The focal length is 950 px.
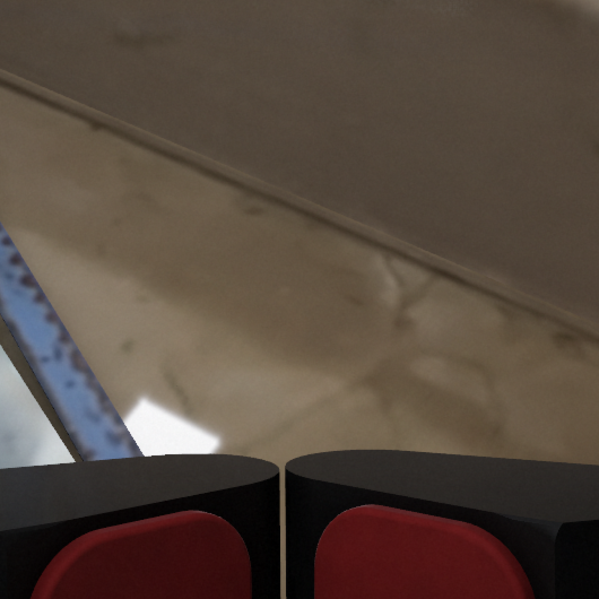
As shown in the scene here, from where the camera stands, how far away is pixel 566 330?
0.894 ft

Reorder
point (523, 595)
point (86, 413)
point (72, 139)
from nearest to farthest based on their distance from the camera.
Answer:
point (523, 595), point (86, 413), point (72, 139)

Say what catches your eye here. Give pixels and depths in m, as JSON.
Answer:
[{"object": "blue hacksaw blade", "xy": [18, 285], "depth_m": 0.258}]

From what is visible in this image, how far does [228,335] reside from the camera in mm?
257

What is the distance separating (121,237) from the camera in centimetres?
27.8

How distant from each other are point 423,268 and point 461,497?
175 mm

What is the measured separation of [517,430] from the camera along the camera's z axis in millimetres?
246

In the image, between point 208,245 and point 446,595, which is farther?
point 208,245

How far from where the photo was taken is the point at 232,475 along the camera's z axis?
0.13 m

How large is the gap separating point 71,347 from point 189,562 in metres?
0.14

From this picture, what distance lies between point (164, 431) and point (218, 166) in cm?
10.5

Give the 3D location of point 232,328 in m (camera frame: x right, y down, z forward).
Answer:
(-0.018, 0.008, 0.259)

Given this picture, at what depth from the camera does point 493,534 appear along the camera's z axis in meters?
0.11

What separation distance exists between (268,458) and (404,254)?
8.5cm

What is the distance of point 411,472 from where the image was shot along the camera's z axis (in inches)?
5.01

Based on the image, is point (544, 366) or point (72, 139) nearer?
point (544, 366)

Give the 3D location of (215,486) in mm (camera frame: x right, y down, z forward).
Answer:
(-11, 23, 119)

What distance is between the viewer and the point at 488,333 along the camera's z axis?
26.8cm
